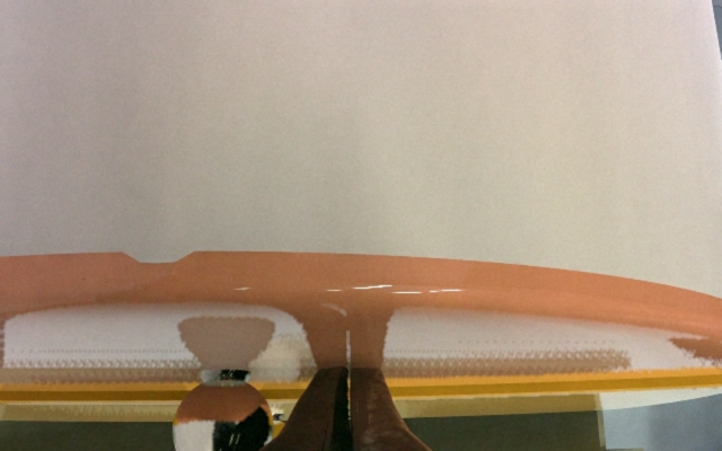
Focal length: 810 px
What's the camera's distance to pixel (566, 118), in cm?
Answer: 11.7 cm
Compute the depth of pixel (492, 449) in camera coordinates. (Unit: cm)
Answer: 29.3 cm
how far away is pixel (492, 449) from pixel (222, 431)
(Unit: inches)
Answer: 7.1 in
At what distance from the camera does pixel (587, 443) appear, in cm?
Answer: 25.9 cm
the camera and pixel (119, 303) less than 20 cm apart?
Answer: yes
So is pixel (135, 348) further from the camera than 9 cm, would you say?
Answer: yes
